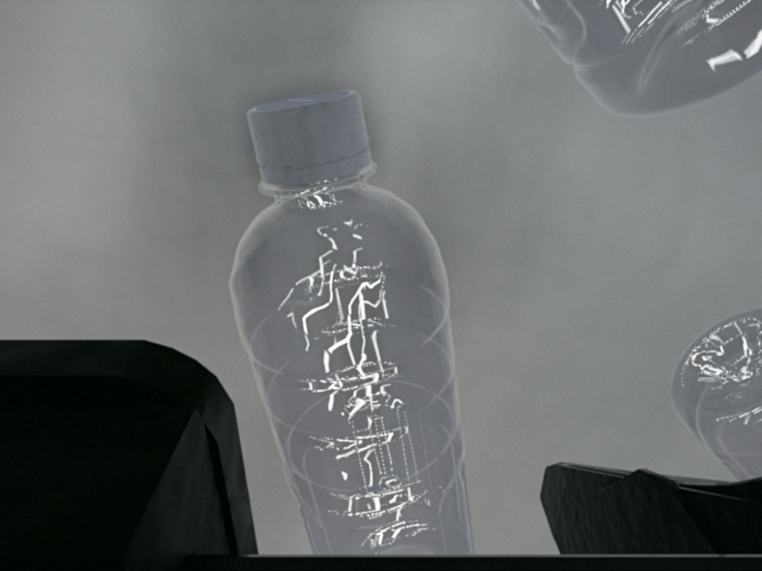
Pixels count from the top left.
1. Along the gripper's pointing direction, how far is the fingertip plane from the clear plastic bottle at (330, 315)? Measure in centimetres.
0.8 cm
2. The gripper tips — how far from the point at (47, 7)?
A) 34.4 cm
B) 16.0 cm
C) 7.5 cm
B) 16.0 cm
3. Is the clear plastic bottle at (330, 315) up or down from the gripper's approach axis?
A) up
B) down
A) up
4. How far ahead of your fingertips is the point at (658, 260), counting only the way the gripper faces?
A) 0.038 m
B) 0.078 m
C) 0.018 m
B) 0.078 m
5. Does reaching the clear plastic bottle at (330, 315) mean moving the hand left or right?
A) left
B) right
A) left
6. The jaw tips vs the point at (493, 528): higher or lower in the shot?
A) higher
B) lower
A) higher
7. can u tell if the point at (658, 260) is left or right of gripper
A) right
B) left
A) right
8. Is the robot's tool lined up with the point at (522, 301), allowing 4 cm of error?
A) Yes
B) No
B) No
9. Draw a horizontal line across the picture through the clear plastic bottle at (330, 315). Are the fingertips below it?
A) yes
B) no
A) yes
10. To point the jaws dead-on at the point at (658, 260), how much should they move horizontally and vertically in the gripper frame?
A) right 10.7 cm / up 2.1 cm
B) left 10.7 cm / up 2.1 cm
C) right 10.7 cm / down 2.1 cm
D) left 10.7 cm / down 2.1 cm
A) right 10.7 cm / up 2.1 cm
